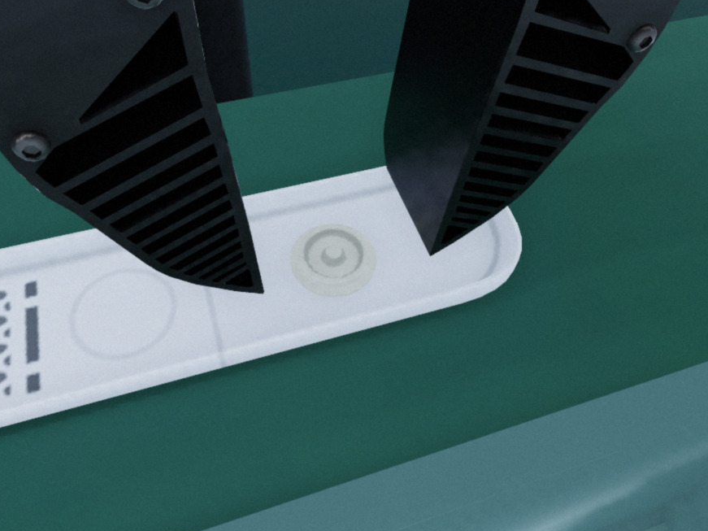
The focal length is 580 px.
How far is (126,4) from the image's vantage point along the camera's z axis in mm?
52

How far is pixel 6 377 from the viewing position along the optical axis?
0.105 meters

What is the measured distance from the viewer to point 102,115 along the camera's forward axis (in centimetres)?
6.0

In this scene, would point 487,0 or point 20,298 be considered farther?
point 20,298

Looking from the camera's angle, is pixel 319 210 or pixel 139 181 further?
pixel 319 210

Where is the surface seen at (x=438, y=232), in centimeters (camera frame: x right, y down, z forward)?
(1.4, -0.6, 10.0)

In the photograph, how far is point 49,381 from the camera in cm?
10.5

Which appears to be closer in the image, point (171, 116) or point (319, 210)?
point (171, 116)

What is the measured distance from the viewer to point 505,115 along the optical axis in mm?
80

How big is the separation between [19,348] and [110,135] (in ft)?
0.207

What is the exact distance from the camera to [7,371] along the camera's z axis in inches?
4.16

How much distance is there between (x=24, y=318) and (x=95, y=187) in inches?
2.26

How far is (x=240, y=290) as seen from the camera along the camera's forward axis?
0.096 meters

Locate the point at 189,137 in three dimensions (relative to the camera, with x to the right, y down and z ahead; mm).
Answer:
(-20, -15, 68)

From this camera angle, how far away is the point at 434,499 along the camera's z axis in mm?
75

